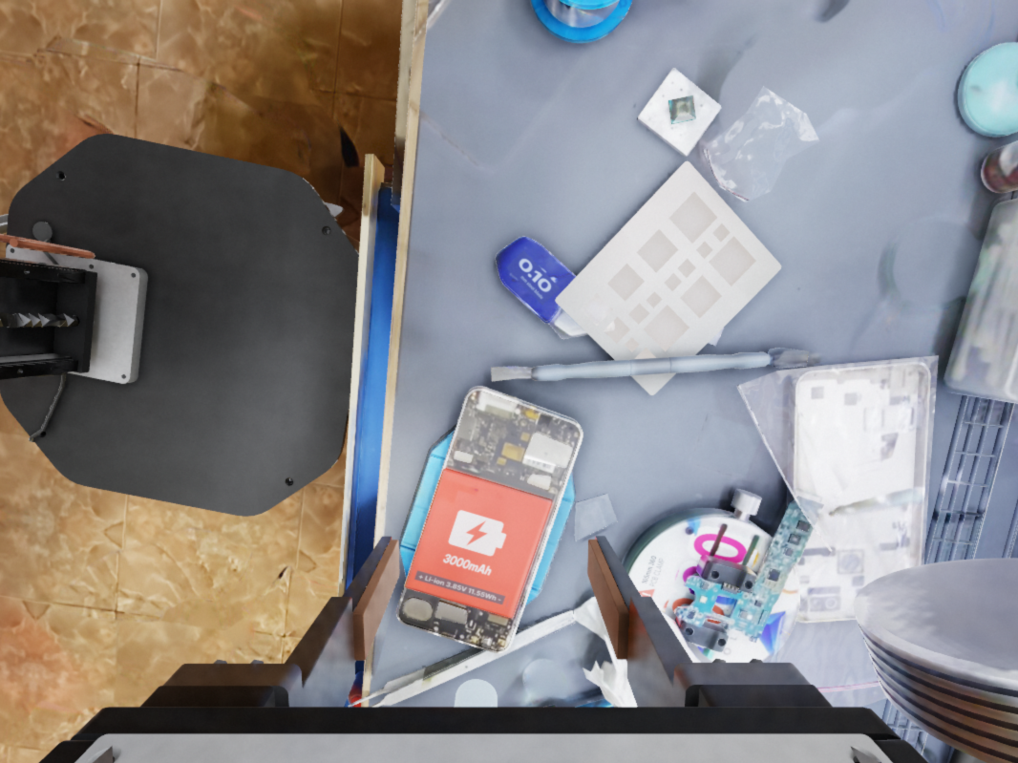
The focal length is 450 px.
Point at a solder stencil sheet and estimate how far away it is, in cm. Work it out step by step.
Location: (631, 307)
Opposite edges: (603, 348), (735, 213)
Apparent size = sqrt((735 - 603)^2 + (348 - 213)^2) = 189 px
Physical size ≈ 10.4 cm
Distance from the camera = focal length * physical size / apparent size = 450 * 10.4 / 189 = 24.8 cm
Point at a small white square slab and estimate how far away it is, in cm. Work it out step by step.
Location: (663, 127)
Opposite edges: (654, 93), (704, 131)
Apparent size = sqrt((704 - 654)^2 + (131 - 93)^2) = 63 px
Physical size ≈ 3.4 cm
Distance from the camera = focal length * physical size / apparent size = 450 * 3.4 / 63 = 24.3 cm
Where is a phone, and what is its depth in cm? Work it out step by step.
Location: (496, 469)
Opposite edges: (449, 639), (529, 402)
Apparent size = sqrt((529 - 449)^2 + (639 - 402)^2) = 250 px
Physical size ≈ 15.3 cm
Distance from the camera = focal length * physical size / apparent size = 450 * 15.3 / 250 = 27.5 cm
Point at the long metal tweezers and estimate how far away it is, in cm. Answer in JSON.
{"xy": [426, 679], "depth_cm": 28.6}
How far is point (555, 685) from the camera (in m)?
0.295
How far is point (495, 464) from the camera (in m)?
0.260
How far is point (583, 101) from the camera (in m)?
0.250
